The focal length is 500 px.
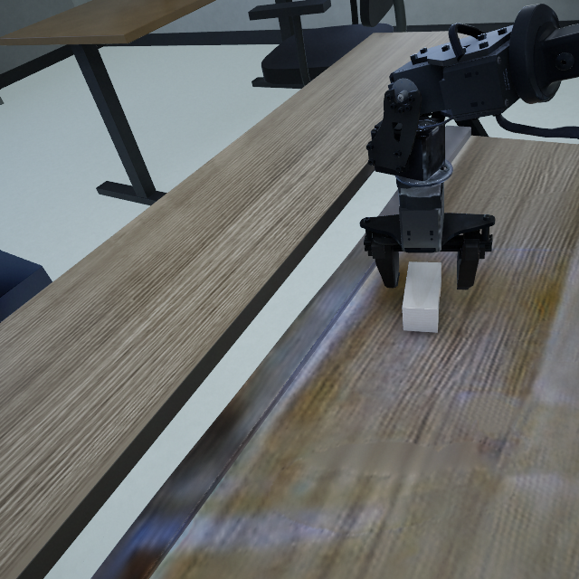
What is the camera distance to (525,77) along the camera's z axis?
26.0 centimetres

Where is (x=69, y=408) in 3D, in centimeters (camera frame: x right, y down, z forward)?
(-11.9, 6.4, 27.0)

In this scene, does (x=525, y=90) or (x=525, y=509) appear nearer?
(x=525, y=90)

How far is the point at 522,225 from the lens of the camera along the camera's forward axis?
52.4cm

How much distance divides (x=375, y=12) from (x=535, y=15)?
1.617 metres

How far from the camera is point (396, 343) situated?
1.433 ft

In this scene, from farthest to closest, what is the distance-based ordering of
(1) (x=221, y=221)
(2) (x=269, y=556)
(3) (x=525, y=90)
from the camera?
(1) (x=221, y=221)
(2) (x=269, y=556)
(3) (x=525, y=90)

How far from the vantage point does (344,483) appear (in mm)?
351

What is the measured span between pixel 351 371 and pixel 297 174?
0.172m

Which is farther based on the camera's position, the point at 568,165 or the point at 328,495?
the point at 568,165

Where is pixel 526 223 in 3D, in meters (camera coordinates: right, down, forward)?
(0.249, -0.070, 0.526)

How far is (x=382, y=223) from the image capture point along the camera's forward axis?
0.403 m

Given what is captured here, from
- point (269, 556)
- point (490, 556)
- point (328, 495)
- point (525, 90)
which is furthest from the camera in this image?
point (328, 495)

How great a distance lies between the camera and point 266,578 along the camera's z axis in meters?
0.314

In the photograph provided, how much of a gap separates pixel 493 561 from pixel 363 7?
166.2 cm

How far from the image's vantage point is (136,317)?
12.46 inches

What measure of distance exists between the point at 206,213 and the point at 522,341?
0.279 m

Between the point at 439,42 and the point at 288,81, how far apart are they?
4.362 ft

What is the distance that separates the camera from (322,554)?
1.045ft

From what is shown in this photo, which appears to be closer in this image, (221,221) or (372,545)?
(372,545)

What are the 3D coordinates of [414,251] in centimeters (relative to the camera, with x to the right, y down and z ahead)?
(9.3, -2.8, 37.1)

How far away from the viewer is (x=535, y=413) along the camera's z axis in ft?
1.191

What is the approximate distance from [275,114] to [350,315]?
22.5 centimetres
